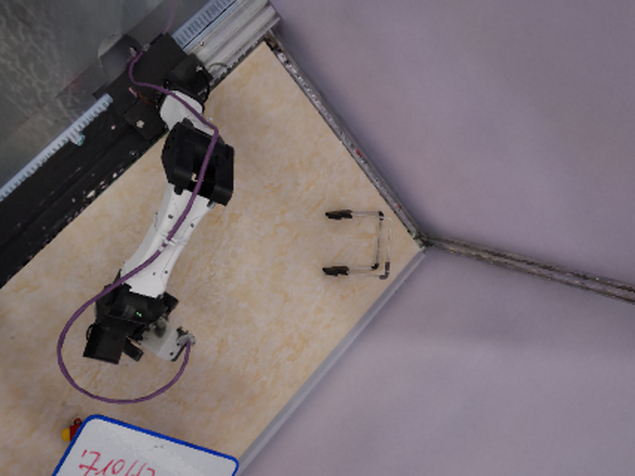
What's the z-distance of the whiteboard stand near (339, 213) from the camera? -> Approximately 1350 mm.
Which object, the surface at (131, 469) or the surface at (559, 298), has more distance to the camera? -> The surface at (559, 298).
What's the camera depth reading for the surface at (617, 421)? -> Approximately 908 mm.
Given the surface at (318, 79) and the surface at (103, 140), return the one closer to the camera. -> The surface at (103, 140).
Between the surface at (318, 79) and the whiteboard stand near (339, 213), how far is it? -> Approximately 335 mm.
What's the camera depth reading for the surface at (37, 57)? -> Approximately 1004 mm.
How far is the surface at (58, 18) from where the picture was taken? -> Approximately 1009 mm.
